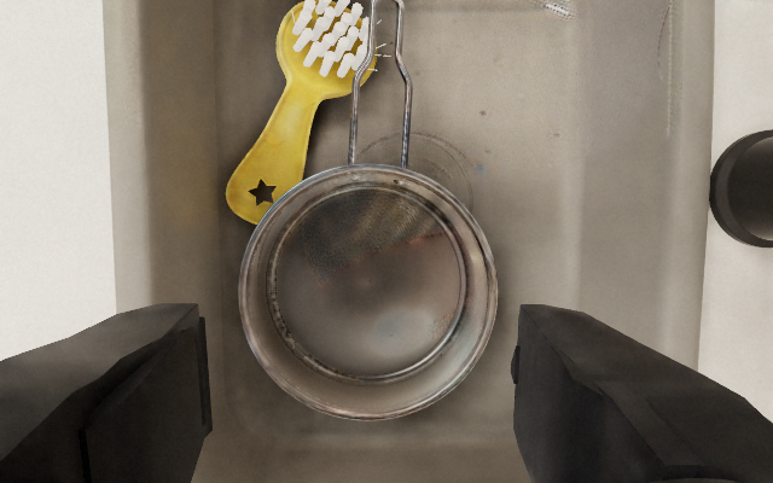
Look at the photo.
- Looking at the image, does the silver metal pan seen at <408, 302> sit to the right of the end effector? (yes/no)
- Yes
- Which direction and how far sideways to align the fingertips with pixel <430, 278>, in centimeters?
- 2.3cm right or so.
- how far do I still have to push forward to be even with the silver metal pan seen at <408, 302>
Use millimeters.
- About 130mm, forward only.
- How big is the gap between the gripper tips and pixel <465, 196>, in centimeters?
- About 14.6cm.
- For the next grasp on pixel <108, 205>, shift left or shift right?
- From what I can see, left.
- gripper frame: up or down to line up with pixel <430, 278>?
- You'd move down.
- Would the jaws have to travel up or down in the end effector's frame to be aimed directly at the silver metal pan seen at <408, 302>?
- It's down in the gripper's frame.
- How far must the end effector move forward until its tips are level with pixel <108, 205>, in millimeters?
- 71mm more.
